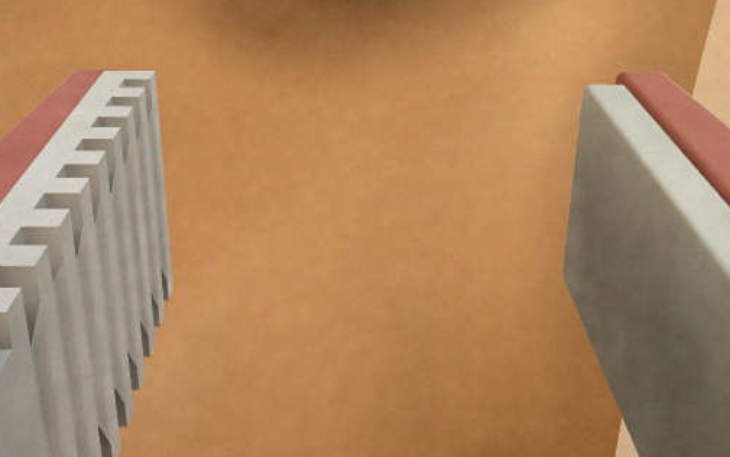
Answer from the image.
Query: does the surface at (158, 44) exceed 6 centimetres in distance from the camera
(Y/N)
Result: Y
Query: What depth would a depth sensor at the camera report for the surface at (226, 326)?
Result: about 14 centimetres
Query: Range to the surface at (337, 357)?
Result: about 14 centimetres
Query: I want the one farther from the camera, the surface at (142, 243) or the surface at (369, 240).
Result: the surface at (369, 240)
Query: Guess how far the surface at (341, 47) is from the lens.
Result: about 13 centimetres
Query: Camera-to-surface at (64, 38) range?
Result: about 13 centimetres
